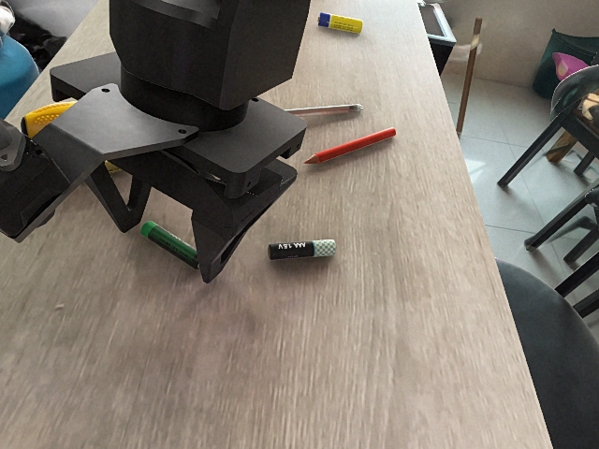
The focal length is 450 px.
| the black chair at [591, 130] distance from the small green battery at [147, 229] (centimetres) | 186 |
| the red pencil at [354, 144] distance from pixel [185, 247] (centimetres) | 17 |
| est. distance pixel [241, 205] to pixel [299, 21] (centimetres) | 8 |
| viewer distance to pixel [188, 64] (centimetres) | 16 |
